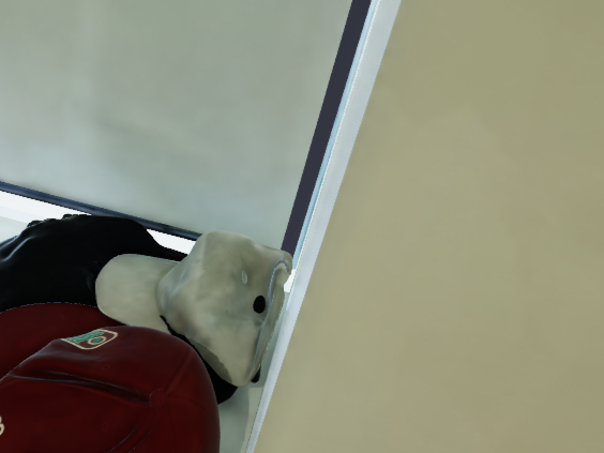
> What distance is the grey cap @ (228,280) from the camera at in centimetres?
55.8
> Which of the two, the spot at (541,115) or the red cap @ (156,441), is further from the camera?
red cap @ (156,441)
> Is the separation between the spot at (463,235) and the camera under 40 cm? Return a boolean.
true
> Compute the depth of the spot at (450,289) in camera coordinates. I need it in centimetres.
22.5
